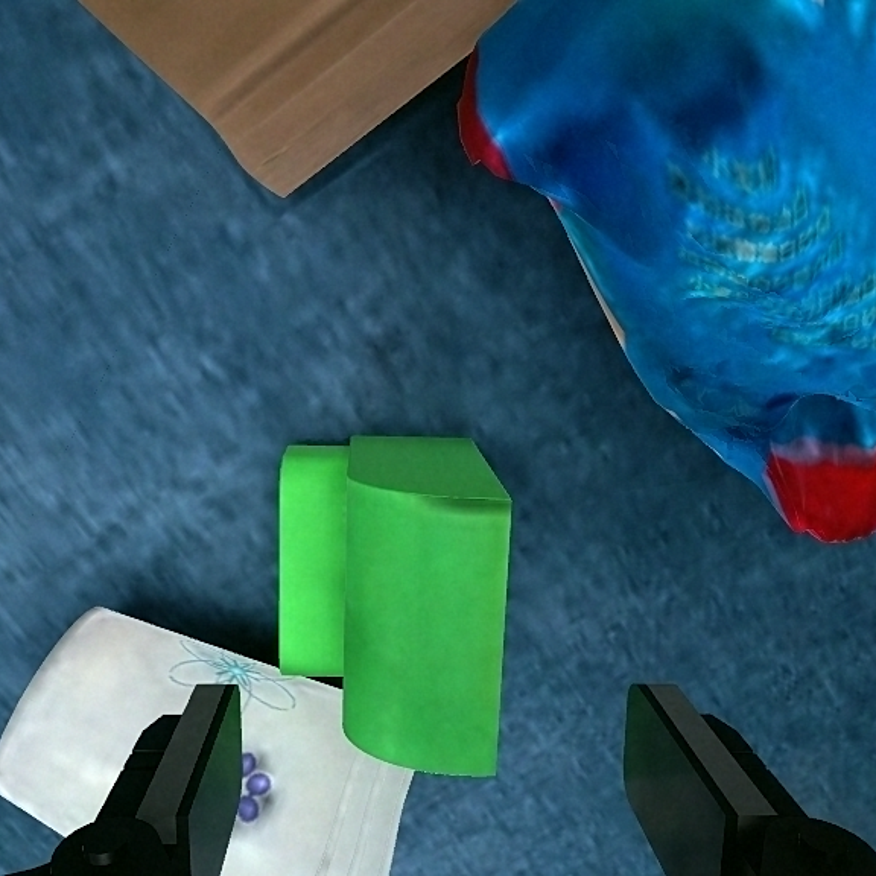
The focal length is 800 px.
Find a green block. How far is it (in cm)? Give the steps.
Location: (353, 586)
Endpoints: (390, 763), (397, 436)
Span in pixels = √((397 − 390)² + (763 − 436)²) = 327 px
Real span ≈ 8.0 cm
Depth = focal length × real span ÷ span in pixels = 800 × 8.0 ÷ 327 = 19.6 cm
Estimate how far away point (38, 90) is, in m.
0.207
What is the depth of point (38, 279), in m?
0.217
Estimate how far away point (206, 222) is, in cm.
21.4
